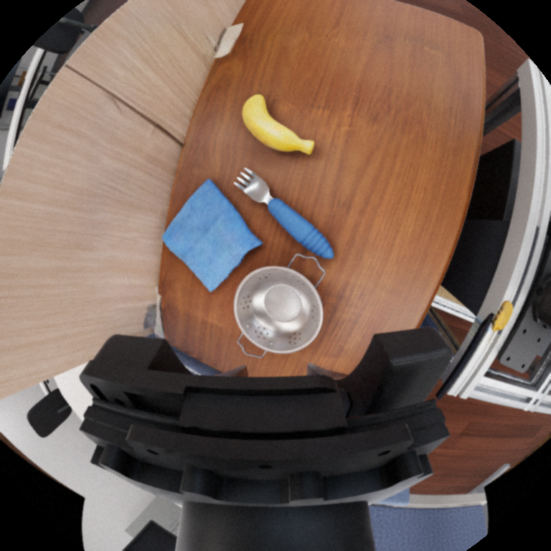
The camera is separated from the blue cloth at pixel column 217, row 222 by 0.27 m.
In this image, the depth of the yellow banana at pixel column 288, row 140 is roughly 0.21 m.
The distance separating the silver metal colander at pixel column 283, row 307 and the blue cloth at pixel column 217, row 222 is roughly 0.13 m.
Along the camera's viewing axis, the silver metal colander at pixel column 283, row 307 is 0.26 m out.
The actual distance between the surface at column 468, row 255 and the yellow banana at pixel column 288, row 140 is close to 0.34 m.
